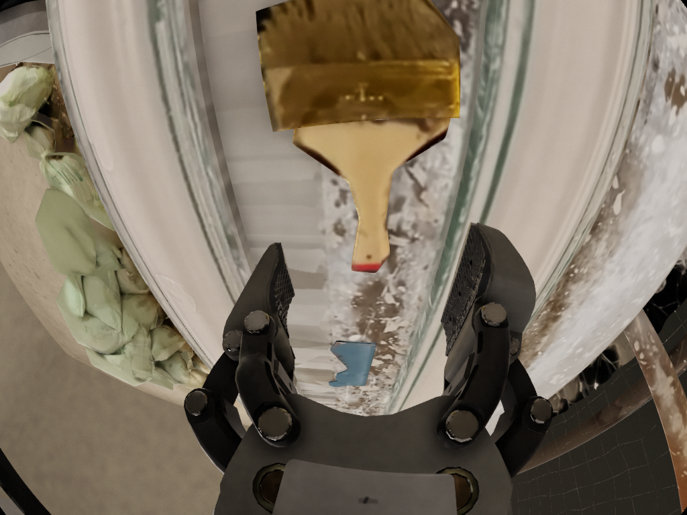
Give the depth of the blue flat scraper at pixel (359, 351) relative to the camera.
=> about 31.3 cm
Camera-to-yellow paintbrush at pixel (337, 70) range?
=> about 12.2 cm
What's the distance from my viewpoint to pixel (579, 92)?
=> about 9.7 cm
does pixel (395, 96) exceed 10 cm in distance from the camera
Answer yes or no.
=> yes
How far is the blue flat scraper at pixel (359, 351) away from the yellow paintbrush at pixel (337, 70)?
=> about 27.3 cm
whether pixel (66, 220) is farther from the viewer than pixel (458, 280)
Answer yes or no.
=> yes
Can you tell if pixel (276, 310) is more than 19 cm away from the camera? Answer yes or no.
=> no
